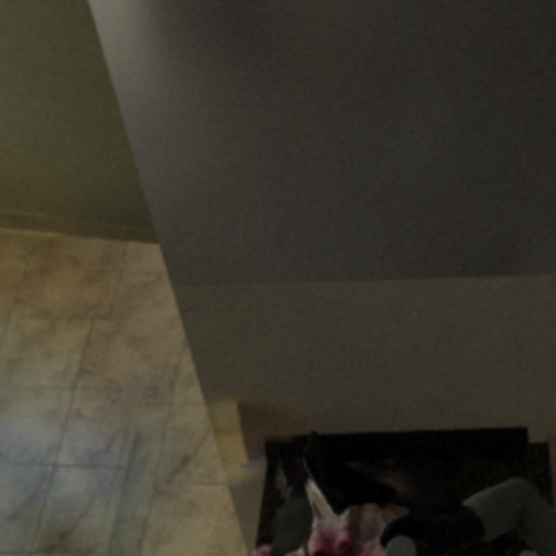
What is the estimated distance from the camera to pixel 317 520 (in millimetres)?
1744

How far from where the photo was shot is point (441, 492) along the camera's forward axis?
1.94 meters

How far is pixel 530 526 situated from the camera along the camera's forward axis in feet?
4.99

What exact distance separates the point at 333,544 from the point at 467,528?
338mm

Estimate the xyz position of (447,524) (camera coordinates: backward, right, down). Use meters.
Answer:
(-1.435, 0.296, 0.439)

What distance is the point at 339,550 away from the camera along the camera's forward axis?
1.67 m

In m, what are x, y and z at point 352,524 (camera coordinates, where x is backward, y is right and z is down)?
(-1.717, 0.152, 0.521)

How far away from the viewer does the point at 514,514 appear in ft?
5.02

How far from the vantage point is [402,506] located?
1.83 m

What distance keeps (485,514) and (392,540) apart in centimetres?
21.0

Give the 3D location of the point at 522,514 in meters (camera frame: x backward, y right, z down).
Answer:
(-1.543, 0.463, 0.455)

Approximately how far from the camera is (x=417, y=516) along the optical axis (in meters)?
1.45

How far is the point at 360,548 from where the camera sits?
1663 millimetres

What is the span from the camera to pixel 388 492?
178.8 centimetres
